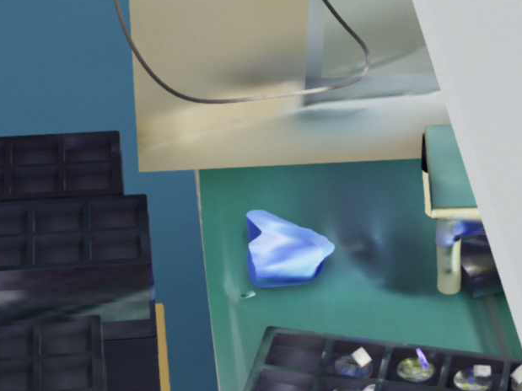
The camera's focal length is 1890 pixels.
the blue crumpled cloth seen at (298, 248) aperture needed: 0.10 meters.
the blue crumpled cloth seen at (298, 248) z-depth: 2.18 meters.
